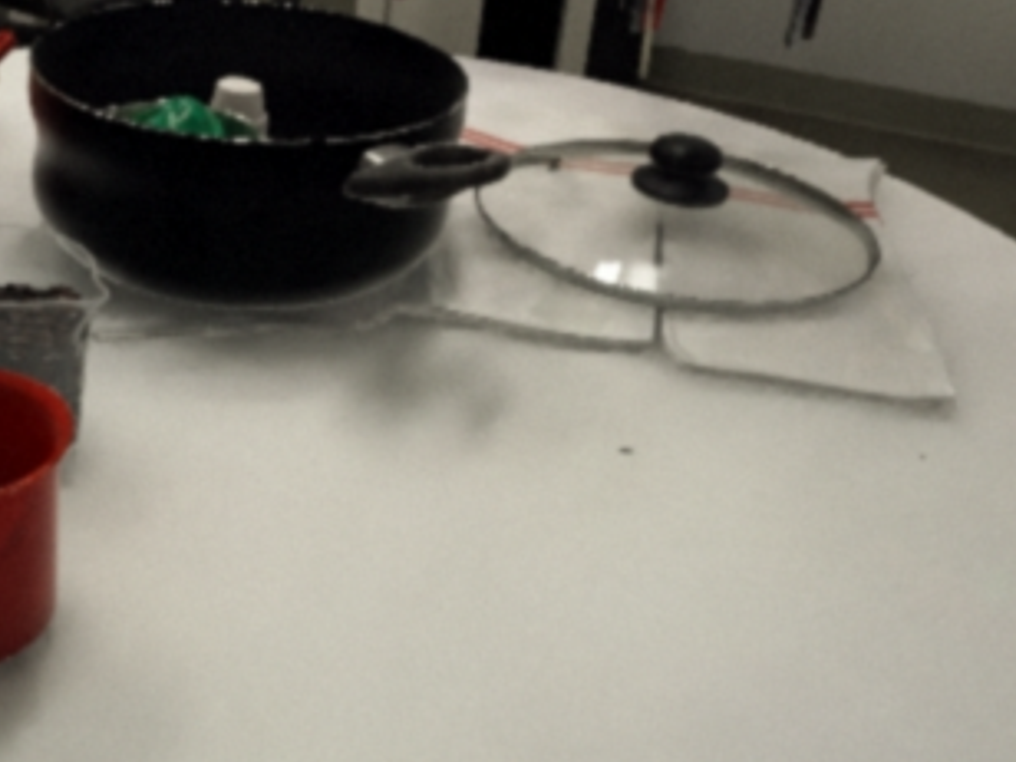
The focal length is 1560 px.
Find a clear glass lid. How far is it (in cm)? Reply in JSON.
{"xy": [681, 206], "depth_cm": 91.7}
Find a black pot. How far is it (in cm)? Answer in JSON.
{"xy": [371, 219], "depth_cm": 79.9}
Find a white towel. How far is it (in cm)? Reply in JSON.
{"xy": [440, 282], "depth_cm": 85.3}
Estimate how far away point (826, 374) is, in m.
0.806
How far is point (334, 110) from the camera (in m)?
0.982
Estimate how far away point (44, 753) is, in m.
0.530
